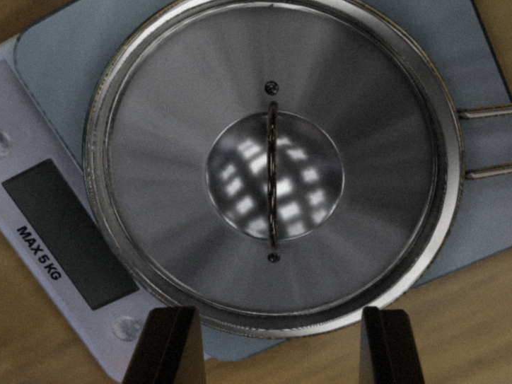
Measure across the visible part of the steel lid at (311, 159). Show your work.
Real span ~ 12.0 cm
Opposite edges: (85, 159), (464, 159)
Apparent span = 464 - 85 = 379 px
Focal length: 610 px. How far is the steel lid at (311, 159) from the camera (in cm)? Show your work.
Depth = focal length * real span / apparent span = 610 * 12.0 / 379 = 19.3 cm
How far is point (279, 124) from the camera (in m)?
0.190
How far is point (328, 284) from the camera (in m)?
0.212
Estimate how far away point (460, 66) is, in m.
0.207
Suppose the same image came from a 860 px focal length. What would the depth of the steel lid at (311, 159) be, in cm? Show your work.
Depth = focal length * real span / apparent span = 860 * 12.0 / 379 = 27.2 cm
